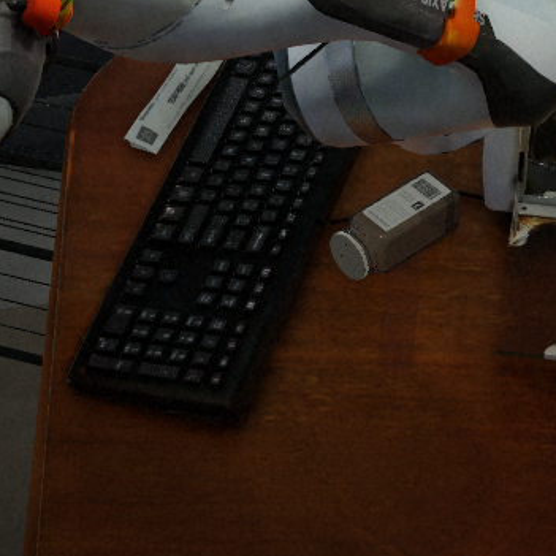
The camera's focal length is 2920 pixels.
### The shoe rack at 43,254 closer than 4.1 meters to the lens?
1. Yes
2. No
1

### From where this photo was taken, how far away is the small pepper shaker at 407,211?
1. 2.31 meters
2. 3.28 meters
1

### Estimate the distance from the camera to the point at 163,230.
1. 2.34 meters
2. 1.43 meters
1

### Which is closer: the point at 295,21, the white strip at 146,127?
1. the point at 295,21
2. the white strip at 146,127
1

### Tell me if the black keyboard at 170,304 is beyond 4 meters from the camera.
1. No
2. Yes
1

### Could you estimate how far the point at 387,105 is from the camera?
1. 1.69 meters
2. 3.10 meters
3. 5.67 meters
1

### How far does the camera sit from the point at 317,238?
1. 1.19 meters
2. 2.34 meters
2

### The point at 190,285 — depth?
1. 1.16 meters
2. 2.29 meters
2

